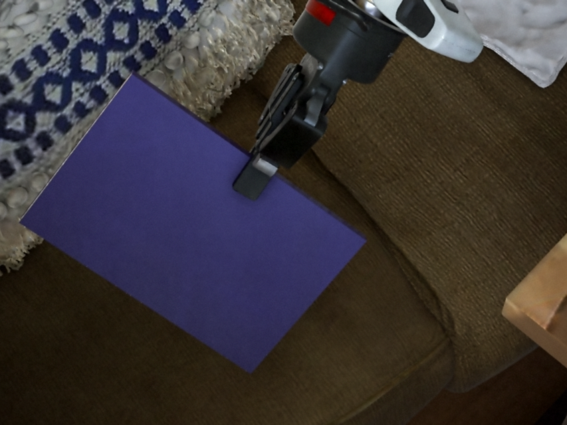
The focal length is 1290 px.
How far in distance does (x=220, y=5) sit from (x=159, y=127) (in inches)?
11.18

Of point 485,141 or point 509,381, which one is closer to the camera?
point 485,141

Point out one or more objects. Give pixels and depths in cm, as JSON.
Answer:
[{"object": "purple book", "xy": [244, 281], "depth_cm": 105.0}]

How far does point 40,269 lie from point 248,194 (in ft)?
0.968

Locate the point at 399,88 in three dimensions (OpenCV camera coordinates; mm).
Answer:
(116, -123, 1287)

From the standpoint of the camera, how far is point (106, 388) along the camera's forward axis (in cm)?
114.3

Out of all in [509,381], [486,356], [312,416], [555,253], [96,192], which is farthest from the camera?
[509,381]

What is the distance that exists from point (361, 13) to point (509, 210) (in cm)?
35.0

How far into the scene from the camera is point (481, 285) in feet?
3.913

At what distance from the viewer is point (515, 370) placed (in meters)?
1.652

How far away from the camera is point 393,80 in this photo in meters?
1.293

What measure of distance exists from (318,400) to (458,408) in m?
0.542

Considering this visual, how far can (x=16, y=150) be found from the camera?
3.812ft

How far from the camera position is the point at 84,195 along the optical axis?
1016mm

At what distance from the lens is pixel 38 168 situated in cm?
117.7

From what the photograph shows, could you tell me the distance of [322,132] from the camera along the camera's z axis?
939 millimetres

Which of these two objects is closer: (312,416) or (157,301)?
(157,301)

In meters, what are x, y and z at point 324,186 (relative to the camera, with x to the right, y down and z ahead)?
(0.039, -0.025, 1.252)
